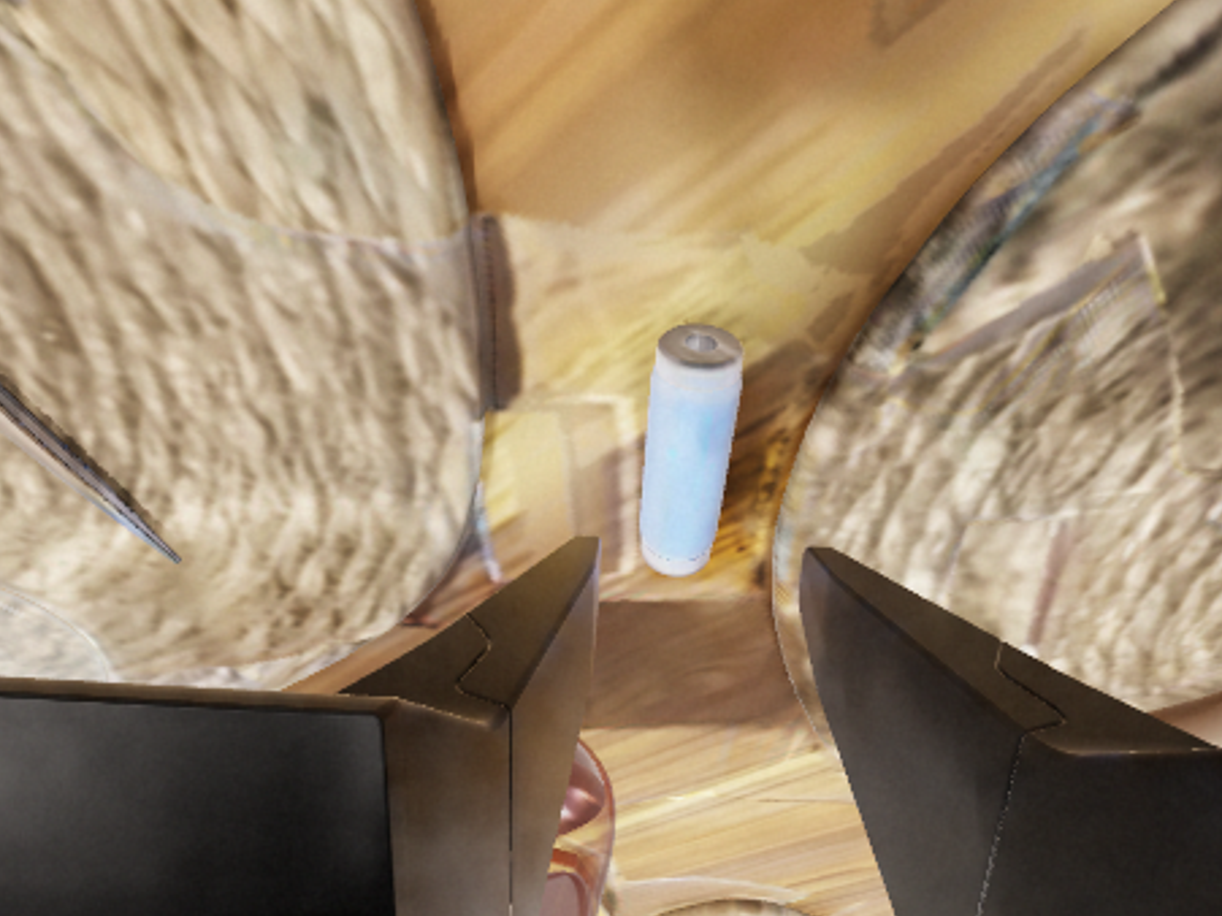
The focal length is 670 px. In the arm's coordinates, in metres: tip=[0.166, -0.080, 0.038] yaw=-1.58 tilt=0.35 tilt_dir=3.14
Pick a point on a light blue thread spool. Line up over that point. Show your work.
Light blue thread spool: at (689, 402)
Spot straight below the gripper: (691, 469)
Error right in the picture ~ -0.002 m
Error up in the picture ~ 0.015 m
Picture right, in the arm's axes = (cos(yaw), sin(yaw)) = (cos(-1.58), sin(-1.58)) = (-0.009, -1.000)
Picture up, in the arm's axes = (-sin(yaw), cos(yaw)) = (1.000, -0.009)
Move = error right * picture right + error up * picture up = -0.002 * (-0.009, -1.000) + 0.015 * (1.000, -0.009) = (0.015, 0.002) m
New position = tip + move = (0.166, -0.080) + (0.015, 0.002) = (0.181, -0.078) m
Length of the move = sqrt(0.015**2 + 0.002**2) = 0.015 m
Lined up before the move (within 0.02 m)? 0.015 < 0.02, so yes
